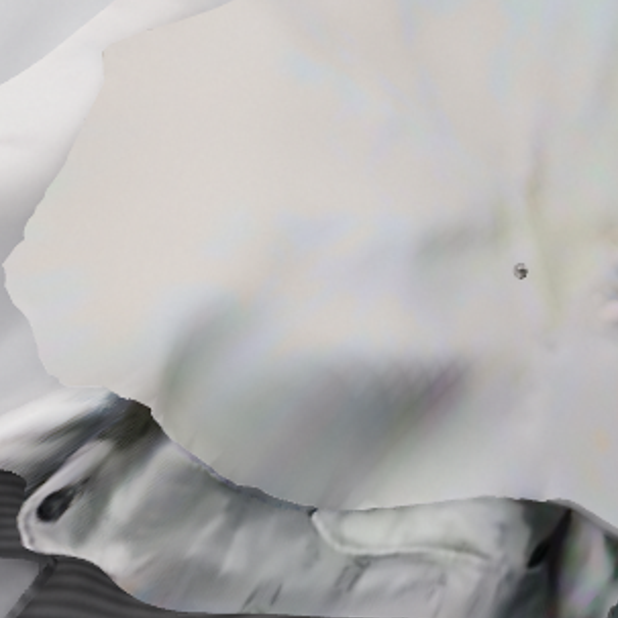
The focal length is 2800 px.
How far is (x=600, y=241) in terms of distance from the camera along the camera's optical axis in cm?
192.0

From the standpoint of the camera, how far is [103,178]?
179.5cm

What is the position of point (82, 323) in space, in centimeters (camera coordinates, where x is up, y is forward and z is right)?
(-0.9, 173.4, -14.0)

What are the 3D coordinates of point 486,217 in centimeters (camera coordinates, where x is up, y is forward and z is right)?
(6.1, 187.1, 11.8)

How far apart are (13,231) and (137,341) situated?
0.492ft

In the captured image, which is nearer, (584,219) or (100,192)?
(100,192)

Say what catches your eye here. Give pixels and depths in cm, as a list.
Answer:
- white cloth (580, 180): 193.5 cm

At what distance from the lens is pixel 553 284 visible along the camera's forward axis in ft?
6.193

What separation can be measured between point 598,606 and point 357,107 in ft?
1.199

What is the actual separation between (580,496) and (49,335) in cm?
37.8

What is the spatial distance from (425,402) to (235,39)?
266 millimetres

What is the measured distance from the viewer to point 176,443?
1762 mm

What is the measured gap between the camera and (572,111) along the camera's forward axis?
6.431ft

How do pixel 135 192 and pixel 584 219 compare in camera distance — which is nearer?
pixel 135 192

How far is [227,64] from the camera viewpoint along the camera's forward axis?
5.975 feet

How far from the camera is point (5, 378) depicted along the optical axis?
176.5 cm

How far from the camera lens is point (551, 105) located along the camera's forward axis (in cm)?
195.5
